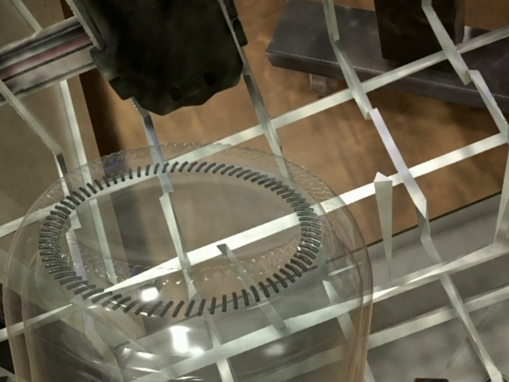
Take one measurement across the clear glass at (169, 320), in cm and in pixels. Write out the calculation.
Physical span ≈ 6.8 cm
Edge pixels: (5, 320), (370, 320)
Span in pixels = 370 - 5 = 365 px
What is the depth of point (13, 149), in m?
0.665
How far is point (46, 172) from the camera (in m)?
0.730
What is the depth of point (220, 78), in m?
0.336
